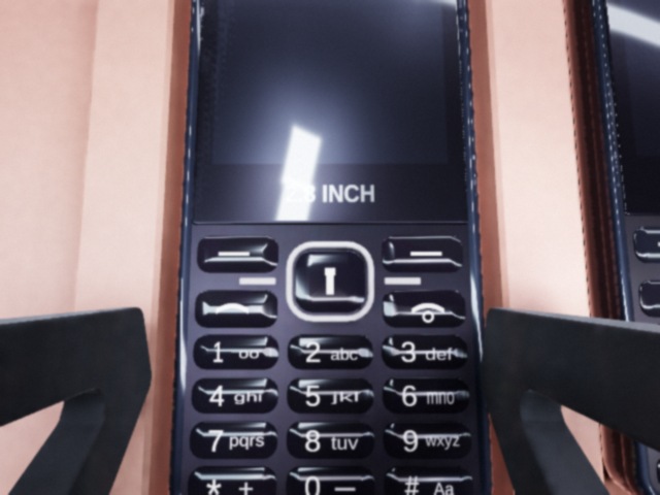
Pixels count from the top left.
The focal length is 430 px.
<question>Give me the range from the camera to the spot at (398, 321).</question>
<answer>0.075 m</answer>
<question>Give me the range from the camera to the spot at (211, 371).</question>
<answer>0.074 m</answer>
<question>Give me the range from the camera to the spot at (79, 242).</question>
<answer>0.078 m</answer>
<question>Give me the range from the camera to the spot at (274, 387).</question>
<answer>0.073 m</answer>
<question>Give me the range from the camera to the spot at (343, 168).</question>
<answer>0.079 m</answer>
